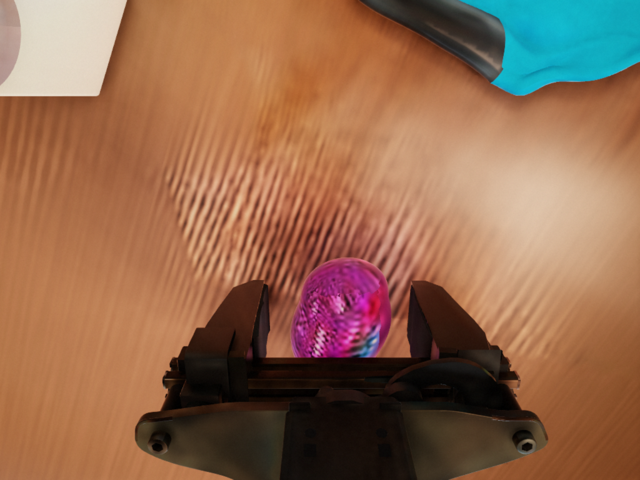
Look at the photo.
The camera sees the purple eggplant located at <351, 315> at a depth of 15 cm.
The range from the camera to the spot at pixel <68, 194> is 17 cm.
From the look of it, the spot at pixel <200, 434> is 12 cm from the camera.
Measured in 3D, the distance from the spot at pixel <556, 44> to the spot at pixel <482, 223> is 6 cm.
Measured point to point, the spot at pixel <299, 420> and the purple eggplant located at <351, 315> are 4 cm apart.
Measured from the camera, the spot at pixel <299, 420> is 11 cm away.
The distance between the lens and the spot at pixel <482, 223> is 17 cm.
